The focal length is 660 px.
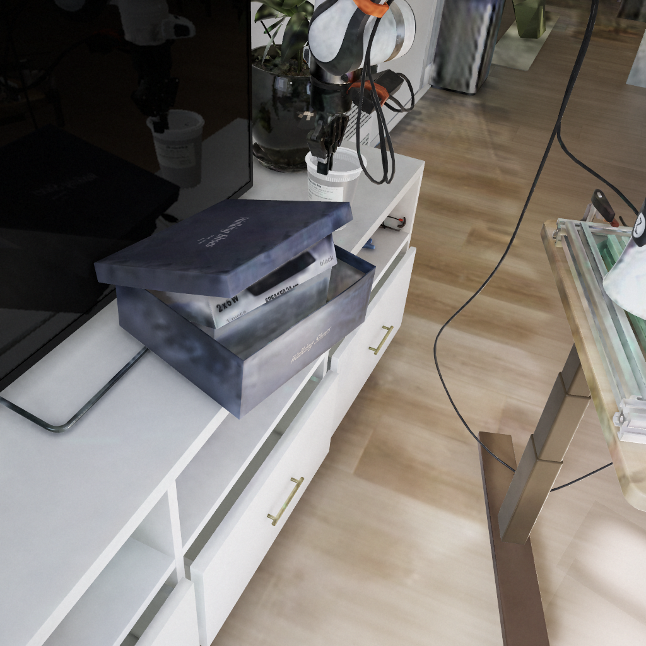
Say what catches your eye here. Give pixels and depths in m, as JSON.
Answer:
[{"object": "dark blue box", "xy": [347, 306], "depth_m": 1.041}]

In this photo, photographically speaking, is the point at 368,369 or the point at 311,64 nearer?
the point at 311,64

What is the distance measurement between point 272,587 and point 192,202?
81.0 cm

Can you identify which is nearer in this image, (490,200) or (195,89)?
(195,89)

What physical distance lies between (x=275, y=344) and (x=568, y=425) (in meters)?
0.604

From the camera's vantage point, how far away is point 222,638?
1303mm

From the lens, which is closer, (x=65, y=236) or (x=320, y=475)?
(x=65, y=236)

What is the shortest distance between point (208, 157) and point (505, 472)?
3.259ft

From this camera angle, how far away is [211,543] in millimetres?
1052

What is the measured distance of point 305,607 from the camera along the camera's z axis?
1365 mm

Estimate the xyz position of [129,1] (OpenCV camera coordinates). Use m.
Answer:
(-0.264, -0.438, 0.899)

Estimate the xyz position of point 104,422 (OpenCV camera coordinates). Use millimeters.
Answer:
(-303, 138, 914)

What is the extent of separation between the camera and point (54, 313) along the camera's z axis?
37.31 inches

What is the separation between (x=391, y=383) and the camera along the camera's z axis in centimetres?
190.1

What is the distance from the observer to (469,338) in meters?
2.086

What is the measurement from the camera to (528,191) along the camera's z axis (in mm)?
2908

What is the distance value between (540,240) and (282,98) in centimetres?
153.4

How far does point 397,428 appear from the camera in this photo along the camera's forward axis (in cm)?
176.8
